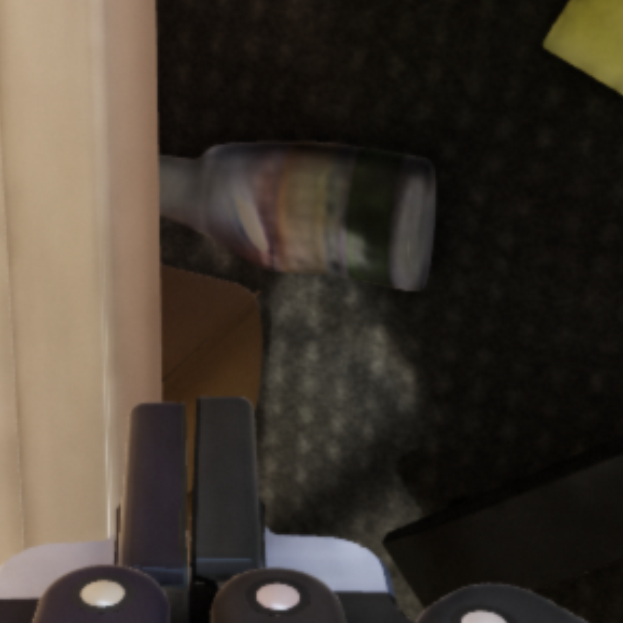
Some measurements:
pixel column 453, row 477 z-depth (mm)	1027
pixel column 565, row 568 z-depth (mm)	931
pixel column 406, row 294 z-depth (mm)	984
pixel column 48, row 70 z-depth (mm)	209
pixel column 281, row 466 z-depth (mm)	1076
pixel column 473, row 113 z-depth (mm)	918
pixel column 412, row 35 distance from lens (mm)	912
Euclidean pixel column 473, row 113–pixel column 565, row 568 (mm)	313
